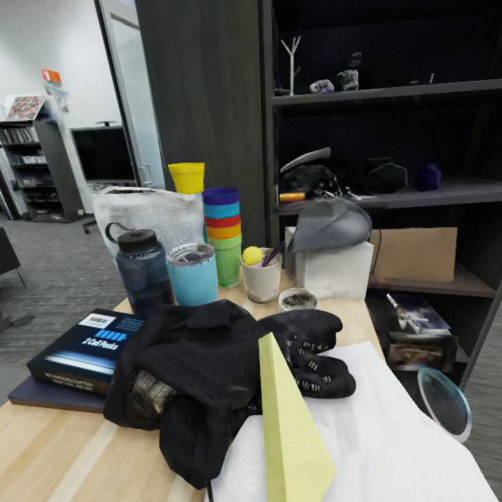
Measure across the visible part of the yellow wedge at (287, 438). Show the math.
Actual size ≈ 6.4 cm
Opposite edges: (264, 440), (322, 437)
Size in pixels = √((322 − 264)² + (440 − 437)²) = 58 px
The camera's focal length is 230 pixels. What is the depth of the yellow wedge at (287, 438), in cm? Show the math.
Distance = focal length × actual size ÷ size in pixels = 230 × 6.4 ÷ 58 = 25.4 cm
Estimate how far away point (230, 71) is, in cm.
78.6
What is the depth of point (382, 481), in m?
0.243
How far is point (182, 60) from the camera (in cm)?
75.9
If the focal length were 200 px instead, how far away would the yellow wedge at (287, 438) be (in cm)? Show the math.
Distance = focal length × actual size ÷ size in pixels = 200 × 6.4 ÷ 58 = 22.1 cm
